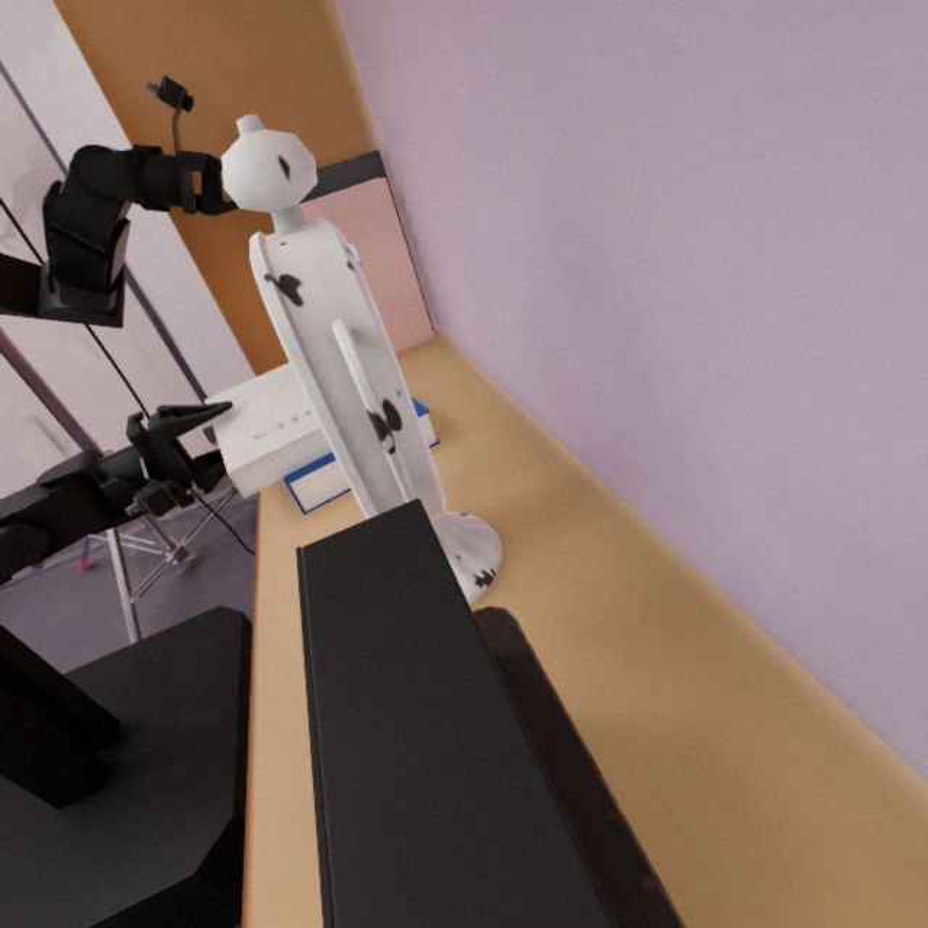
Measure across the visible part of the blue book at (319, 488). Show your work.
Physical size ~ 4.5 cm
Edges: (307, 464), (326, 503)
Apparent size = sqrt((326 - 307)**2 + (503 - 464)**2) = 43 px
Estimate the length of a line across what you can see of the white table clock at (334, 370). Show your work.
Physical size ~ 4.5 cm
Edges: (301, 387), (391, 343)
Apparent size = sqrt((391 - 301)**2 + (387 - 343)**2) = 100 px
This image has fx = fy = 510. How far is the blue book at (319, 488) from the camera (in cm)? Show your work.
Depth = focal length * physical size / apparent size = 510 * 4.5 / 43 = 53.4 cm
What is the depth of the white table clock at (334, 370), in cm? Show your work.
Depth = focal length * physical size / apparent size = 510 * 4.5 / 100 = 22.9 cm
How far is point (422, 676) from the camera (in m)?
0.113
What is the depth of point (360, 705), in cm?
11.2
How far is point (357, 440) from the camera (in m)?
0.246
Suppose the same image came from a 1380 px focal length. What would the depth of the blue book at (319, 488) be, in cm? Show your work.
Depth = focal length * physical size / apparent size = 1380 * 4.5 / 43 = 144.4 cm
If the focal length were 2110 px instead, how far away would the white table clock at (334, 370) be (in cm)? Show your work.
Depth = focal length * physical size / apparent size = 2110 * 4.5 / 100 = 95.0 cm
